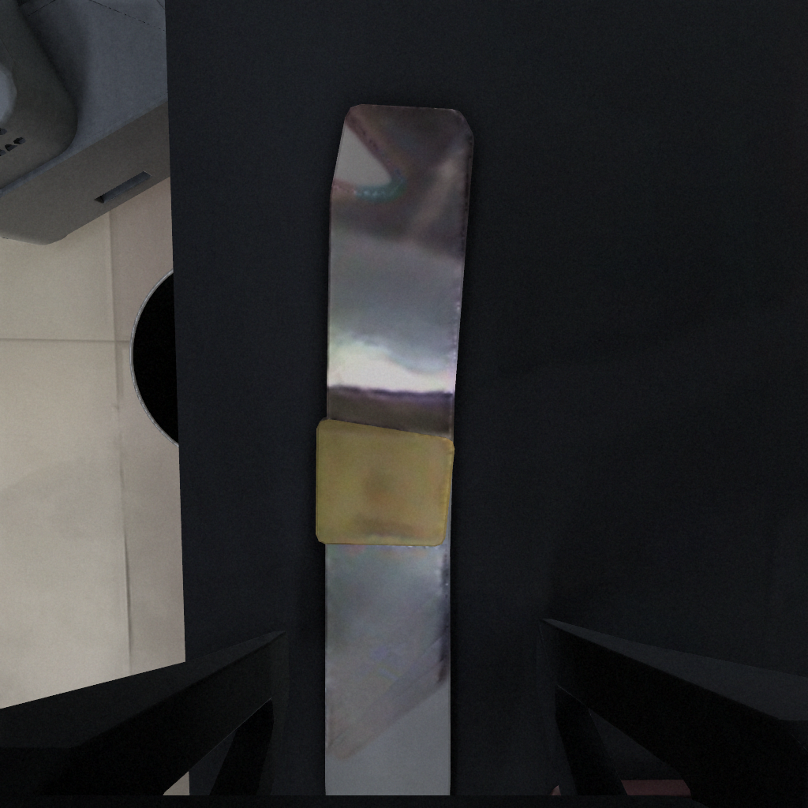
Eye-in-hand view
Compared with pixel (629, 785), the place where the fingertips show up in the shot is higher.
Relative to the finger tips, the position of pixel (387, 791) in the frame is lower.
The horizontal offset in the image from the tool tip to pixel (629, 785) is 0.048 meters right.
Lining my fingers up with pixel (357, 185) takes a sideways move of 0.010 meters left.
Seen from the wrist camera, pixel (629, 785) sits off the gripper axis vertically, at 0.034 meters down.
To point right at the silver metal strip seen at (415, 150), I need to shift 0.001 meters right and 0.099 meters up.
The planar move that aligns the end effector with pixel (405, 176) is 0.001 meters left and 0.094 meters up.
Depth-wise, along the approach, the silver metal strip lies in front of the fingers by 0.005 meters.
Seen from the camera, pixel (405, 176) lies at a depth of 0.114 meters.
